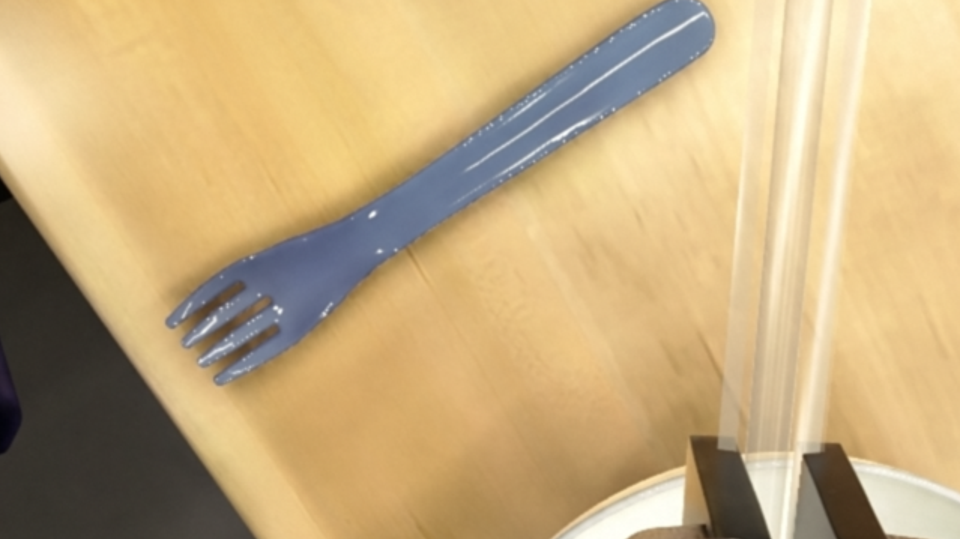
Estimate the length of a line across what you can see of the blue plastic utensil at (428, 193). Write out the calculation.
Actual size ≈ 14.8 cm
Endpoints: (270, 299), (707, 8)
Size in the image = √((707 - 270)² + (299 - 8)²) = 525 px
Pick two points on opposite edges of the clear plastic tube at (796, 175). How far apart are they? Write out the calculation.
Actual size ≈ 1.6 cm
Endpoints: (741, 170), (851, 181)
Size in the image = √((851 - 741)² + (181 - 170)²) = 111 px
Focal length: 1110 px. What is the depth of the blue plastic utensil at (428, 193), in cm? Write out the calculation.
Distance from the camera = focal length × actual size / size in the image = 1110 × 14.8 / 525 = 31.3 cm
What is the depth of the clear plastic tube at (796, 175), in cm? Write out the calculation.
Distance from the camera = focal length × actual size / size in the image = 1110 × 1.6 / 111 = 16.0 cm
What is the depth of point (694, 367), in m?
0.333
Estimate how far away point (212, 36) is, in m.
0.298
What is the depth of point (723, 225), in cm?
32.1
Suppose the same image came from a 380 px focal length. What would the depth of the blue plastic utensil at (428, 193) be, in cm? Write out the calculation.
Distance from the camera = focal length × actual size / size in the image = 380 × 14.8 / 525 = 10.7 cm
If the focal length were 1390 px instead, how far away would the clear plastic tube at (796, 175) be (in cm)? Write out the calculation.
Distance from the camera = focal length × actual size / size in the image = 1390 × 1.6 / 111 = 20.0 cm
